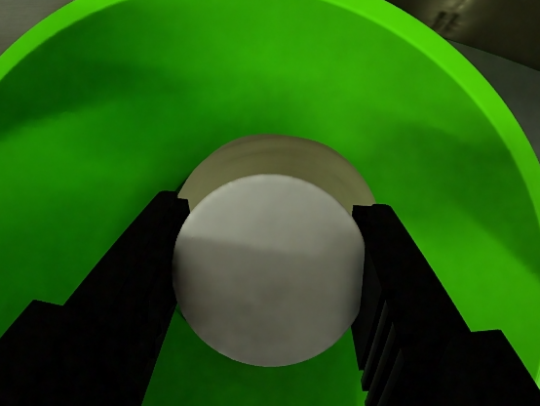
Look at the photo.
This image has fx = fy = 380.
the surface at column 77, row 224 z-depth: 10.0 in
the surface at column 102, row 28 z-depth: 5.1 in
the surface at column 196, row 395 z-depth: 12.0 in
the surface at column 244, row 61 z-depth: 7.3 in
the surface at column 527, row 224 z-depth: 4.8 in
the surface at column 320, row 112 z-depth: 9.3 in
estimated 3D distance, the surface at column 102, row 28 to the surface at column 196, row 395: 11.8 in
